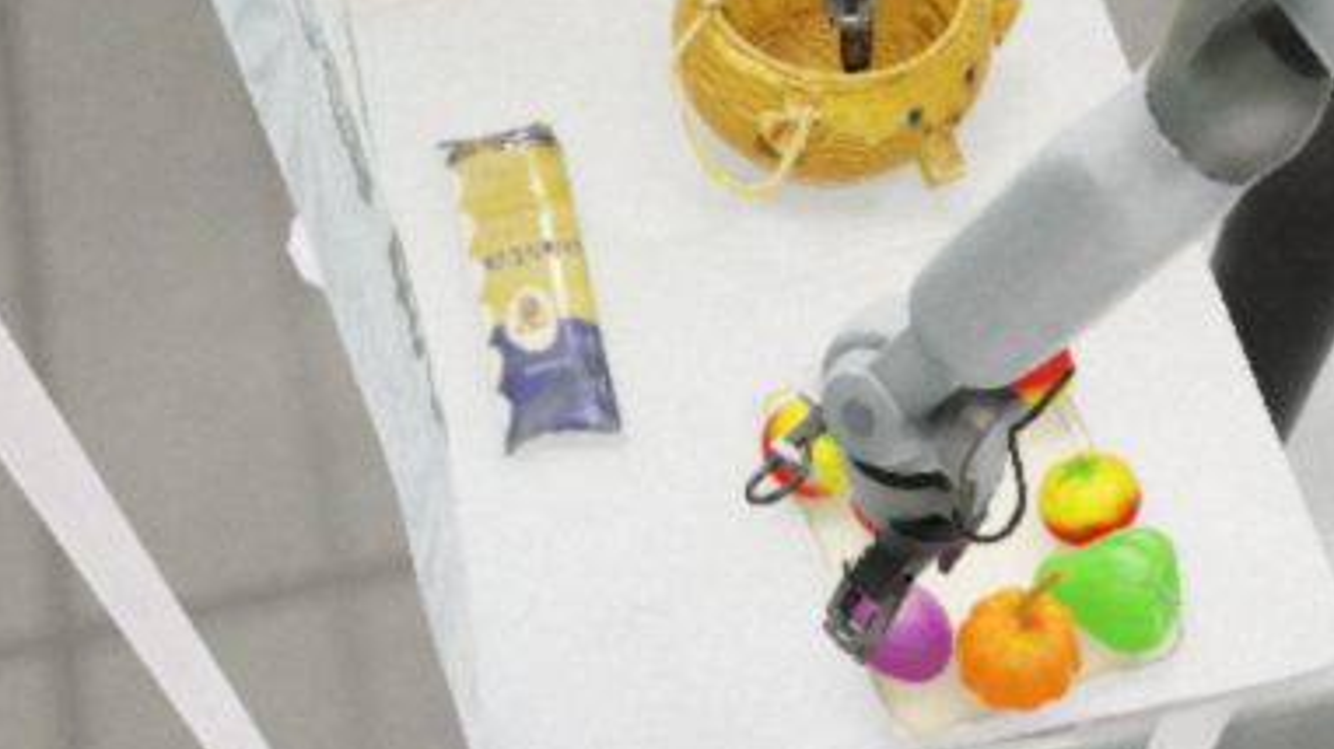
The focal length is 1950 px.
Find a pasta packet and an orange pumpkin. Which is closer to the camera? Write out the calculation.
Pasta packet: pixel (544, 302), depth ~ 144.4 cm
Orange pumpkin: pixel (1013, 631), depth ~ 130.3 cm
Compare the depths: 130.3 < 144.4
Answer: orange pumpkin
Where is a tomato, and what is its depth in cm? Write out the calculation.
Pixel: (1108, 498)
Edge pixels: (1040, 517), (1133, 475)
Size in pixels = sqrt((1133 - 1040)**2 + (517 - 475)**2) = 102 px
Actual size ~ 7.0 cm
Distance from the camera = focal length * actual size / size in pixels = 1950 * 7.0 / 102 = 133.8 cm
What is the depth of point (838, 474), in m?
1.356
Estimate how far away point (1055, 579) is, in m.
1.276
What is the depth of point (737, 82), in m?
1.418
